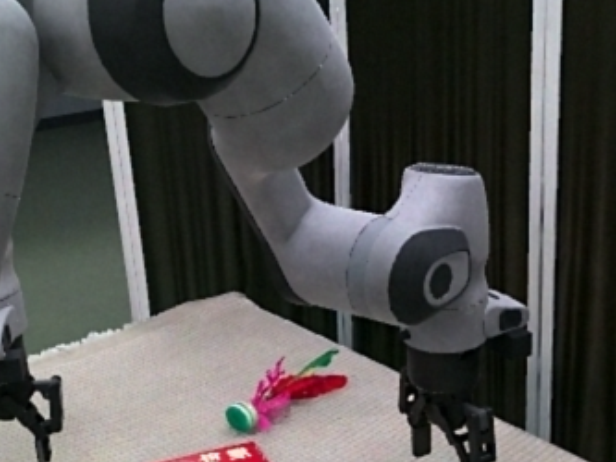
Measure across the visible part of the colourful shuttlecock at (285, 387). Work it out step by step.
Real size ≈ 15.5 cm
Opposite edges: (227, 419), (329, 363)
Size in pixels = √((329 − 227)² + (419 − 363)²) = 116 px
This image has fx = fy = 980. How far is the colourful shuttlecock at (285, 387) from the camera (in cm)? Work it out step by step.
Distance = focal length × real size ÷ size in pixels = 980 × 15.5 ÷ 116 = 130.9 cm
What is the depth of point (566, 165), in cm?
142.2
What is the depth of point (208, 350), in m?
1.53
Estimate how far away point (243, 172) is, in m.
0.78
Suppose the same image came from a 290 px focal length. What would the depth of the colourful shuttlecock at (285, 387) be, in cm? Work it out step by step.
Distance = focal length × real size ÷ size in pixels = 290 × 15.5 ÷ 116 = 38.8 cm
